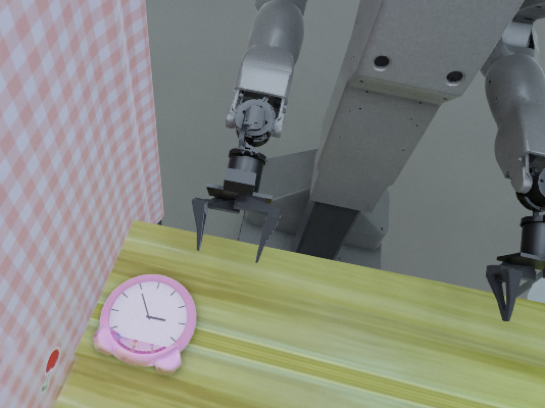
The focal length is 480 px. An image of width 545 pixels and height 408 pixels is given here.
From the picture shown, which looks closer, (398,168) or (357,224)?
(398,168)

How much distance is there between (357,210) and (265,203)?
572mm

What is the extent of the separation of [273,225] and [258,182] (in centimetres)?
7.7

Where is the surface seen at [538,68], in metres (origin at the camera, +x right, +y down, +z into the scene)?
(0.499, -0.254, 0.923)

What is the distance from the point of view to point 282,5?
92.2 cm

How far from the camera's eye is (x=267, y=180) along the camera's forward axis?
164.0 cm

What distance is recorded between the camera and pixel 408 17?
2.330 ft

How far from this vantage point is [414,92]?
84.9 cm

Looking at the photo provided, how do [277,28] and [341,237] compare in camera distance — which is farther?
[341,237]

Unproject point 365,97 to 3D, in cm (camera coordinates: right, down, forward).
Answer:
(17.7, -20.3, 92.2)

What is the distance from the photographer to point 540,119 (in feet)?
2.720

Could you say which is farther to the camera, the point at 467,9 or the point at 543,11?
the point at 543,11

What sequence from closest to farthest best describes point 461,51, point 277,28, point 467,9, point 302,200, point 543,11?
1. point 467,9
2. point 461,51
3. point 277,28
4. point 543,11
5. point 302,200

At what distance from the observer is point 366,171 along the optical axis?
109.9 centimetres

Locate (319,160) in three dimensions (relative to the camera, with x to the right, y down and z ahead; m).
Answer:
(0.108, -0.099, 1.098)

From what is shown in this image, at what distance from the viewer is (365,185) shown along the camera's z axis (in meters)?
1.139

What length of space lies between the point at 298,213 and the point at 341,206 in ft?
1.256

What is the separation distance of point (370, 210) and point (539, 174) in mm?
487

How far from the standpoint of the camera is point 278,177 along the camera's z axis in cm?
162.4

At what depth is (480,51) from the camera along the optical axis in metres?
0.739

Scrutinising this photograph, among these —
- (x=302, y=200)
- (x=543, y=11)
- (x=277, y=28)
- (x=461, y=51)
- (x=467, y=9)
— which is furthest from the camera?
(x=302, y=200)

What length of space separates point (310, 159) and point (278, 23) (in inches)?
29.77

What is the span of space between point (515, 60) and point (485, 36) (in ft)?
0.882
